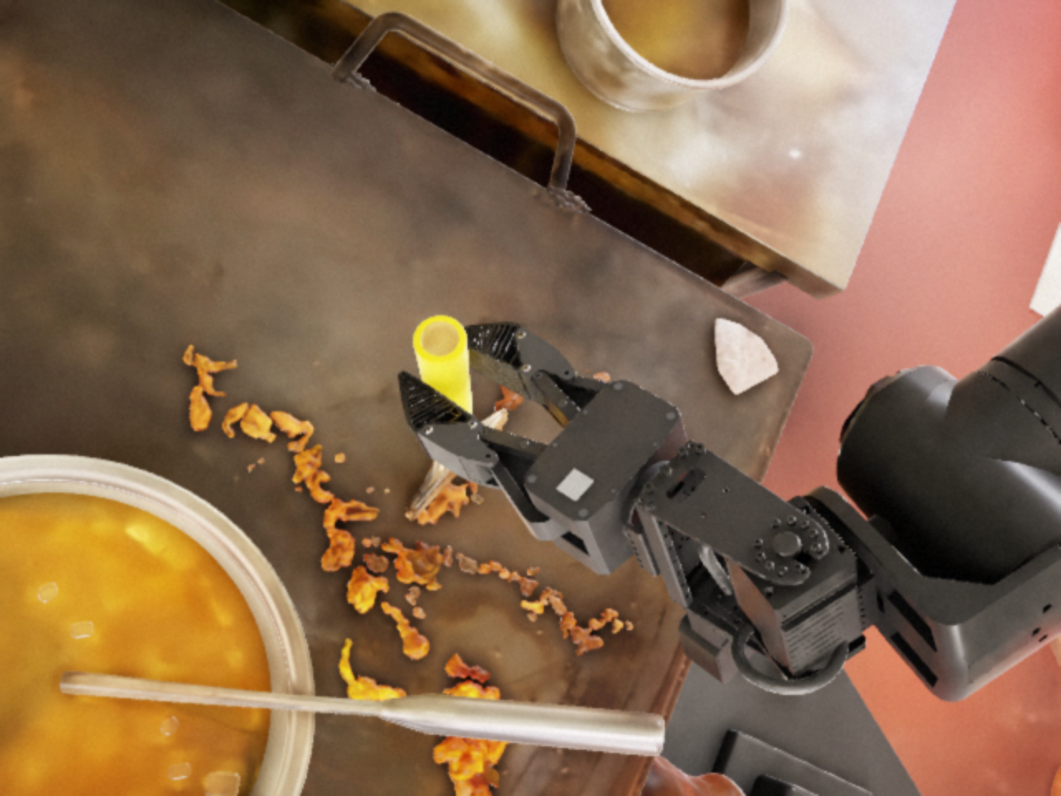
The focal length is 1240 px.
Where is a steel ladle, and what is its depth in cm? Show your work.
Pixel: (476, 710)
Edges: (61, 678), (662, 735)
Size in pixels = √((662 − 61)² + (735 − 678)²) = 604 px
Physical size ≈ 33.4 cm
Depth = focal length × physical size ÷ size in pixels = 1240 × 33.4 ÷ 604 = 68.6 cm
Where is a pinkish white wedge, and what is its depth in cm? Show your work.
Pixel: (743, 370)
Edges: (721, 318), (757, 384)
Size in pixels = √((757 − 721)² + (384 − 318)²) = 75 px
Physical size ≈ 5.7 cm
Depth = focal length × physical size ÷ size in pixels = 1240 × 5.7 ÷ 75 = 94.2 cm
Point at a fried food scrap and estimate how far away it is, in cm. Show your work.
Pixel: (455, 493)
Edges: (431, 523), (467, 484)
Size in pixels = √((467 − 431)² + (523 − 484)²) = 53 px
Physical size ≈ 3.7 cm
Depth = focal length × physical size ÷ size in pixels = 1240 × 3.7 ÷ 53 = 86.6 cm
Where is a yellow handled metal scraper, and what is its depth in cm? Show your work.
Pixel: (433, 347)
Edges: (419, 367), (468, 363)
Size in pixels = √((468 − 419)² + (367 − 363)²) = 49 px
Physical size ≈ 2.7 cm
Depth = focal length × physical size ÷ size in pixels = 1240 × 2.7 ÷ 49 = 68.3 cm
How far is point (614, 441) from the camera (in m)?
0.615
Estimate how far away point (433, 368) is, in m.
0.671
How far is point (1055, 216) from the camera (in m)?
2.211
